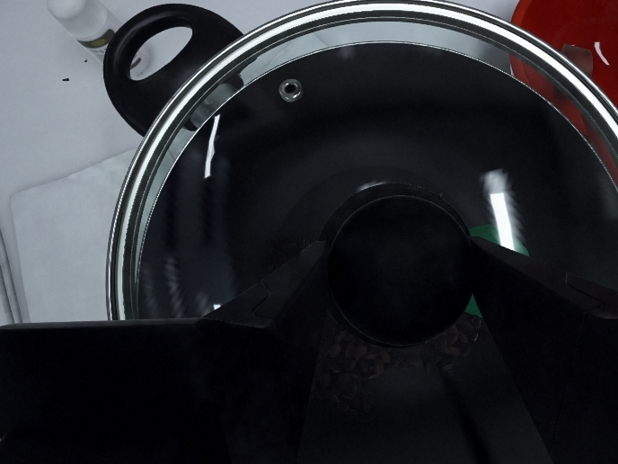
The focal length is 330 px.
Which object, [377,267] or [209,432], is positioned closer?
[209,432]

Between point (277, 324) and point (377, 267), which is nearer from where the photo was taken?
point (277, 324)

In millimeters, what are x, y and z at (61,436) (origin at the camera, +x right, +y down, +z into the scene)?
(-29, 24, 48)

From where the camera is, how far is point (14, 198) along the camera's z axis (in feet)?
1.027

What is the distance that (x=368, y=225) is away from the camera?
0.096 metres

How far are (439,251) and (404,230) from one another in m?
0.012

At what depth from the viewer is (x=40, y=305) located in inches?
11.69

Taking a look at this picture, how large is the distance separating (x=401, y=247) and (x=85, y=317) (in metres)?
0.283

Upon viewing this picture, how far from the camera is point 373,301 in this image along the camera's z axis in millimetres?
94

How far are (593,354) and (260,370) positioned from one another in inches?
2.21

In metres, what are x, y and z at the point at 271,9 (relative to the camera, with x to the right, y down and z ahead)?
(-0.031, -0.215, 0.305)

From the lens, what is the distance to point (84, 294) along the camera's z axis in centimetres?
29.2

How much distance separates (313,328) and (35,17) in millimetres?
436

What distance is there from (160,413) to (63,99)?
37.5cm

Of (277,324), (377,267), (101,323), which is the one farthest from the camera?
(377,267)

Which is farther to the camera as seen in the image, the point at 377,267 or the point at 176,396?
the point at 377,267

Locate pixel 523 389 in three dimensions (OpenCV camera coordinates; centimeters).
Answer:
(5.2, 3.7, 7.5)

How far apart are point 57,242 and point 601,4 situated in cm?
48.6

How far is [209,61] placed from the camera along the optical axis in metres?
0.152

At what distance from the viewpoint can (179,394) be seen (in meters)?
0.044

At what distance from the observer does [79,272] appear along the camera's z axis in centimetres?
29.5

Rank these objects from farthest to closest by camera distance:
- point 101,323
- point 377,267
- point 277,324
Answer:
point 377,267
point 277,324
point 101,323

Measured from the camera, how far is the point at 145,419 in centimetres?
4.7
